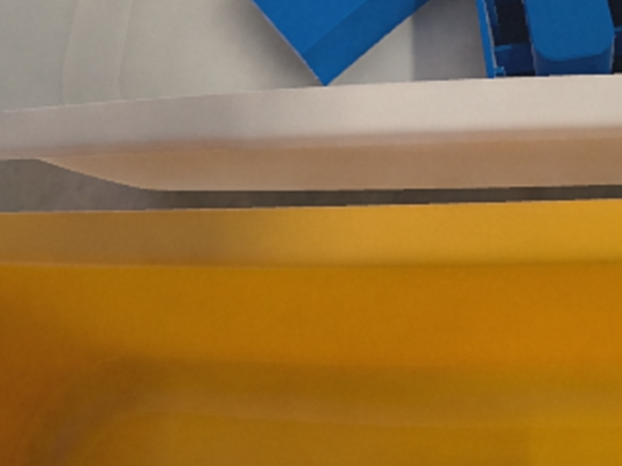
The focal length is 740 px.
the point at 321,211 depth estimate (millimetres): 78
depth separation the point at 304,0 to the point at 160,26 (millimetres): 32
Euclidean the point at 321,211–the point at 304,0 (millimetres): 80
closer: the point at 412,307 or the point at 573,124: point at 573,124
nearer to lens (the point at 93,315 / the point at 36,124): point at 36,124
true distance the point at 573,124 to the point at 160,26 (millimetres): 130
